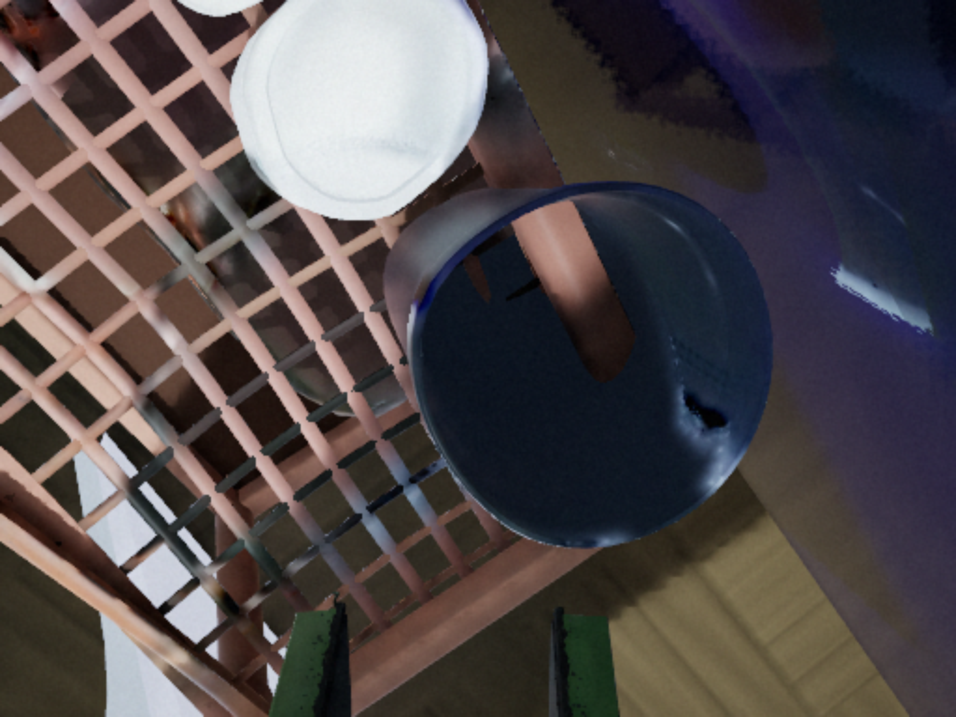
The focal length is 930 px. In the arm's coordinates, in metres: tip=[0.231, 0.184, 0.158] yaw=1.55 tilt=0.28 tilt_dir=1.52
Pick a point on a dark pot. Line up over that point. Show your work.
Dark pot: pixel (506, 441)
Going straight down, the gripper lands at: (331, 334)
Offset right in the picture ~ 0.045 m
Offset up in the picture ~ -0.021 m
Picture right, in the arm's axes = (cos(yaw), sin(yaw)) = (cos(1.55), sin(1.55)) = (0.021, 1.000)
Picture up, in the arm's axes = (-sin(yaw), cos(yaw)) = (-1.000, 0.021)
Move = offset right * picture right + offset up * picture up = 0.045 * (0.021, 1.000) + (-0.021) * (-1.000, 0.021) = (0.022, 0.045) m
Target = tip + move = (0.231, 0.184) + (0.022, 0.045) = (0.253, 0.229) m
Distance to move = sqrt(0.022**2 + 0.045**2) = 0.050 m
Lined up to begin with (within 0.02 m)? 0.050 >= 0.02, so no
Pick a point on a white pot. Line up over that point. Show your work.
White pot: pixel (411, 70)
Going straight down, the gripper lands at: (331, 334)
Offset right in the picture ~ 0.015 m
Offset up in the picture ~ 0.086 m
Picture right, in the arm's axes = (cos(yaw), sin(yaw)) = (cos(1.55), sin(1.55)) = (0.021, 1.000)
Picture up, in the arm's axes = (-sin(yaw), cos(yaw)) = (-1.000, 0.021)
Move = offset right * picture right + offset up * picture up = 0.015 * (0.021, 1.000) + 0.086 * (-1.000, 0.021) = (-0.086, 0.017) m
Target = tip + move = (0.231, 0.184) + (-0.086, 0.017) = (0.145, 0.201) m
Distance to move = sqrt((-0.086)**2 + 0.017**2) = 0.088 m
Lined up to begin with (within 0.02 m)? 0.088 >= 0.02, so no
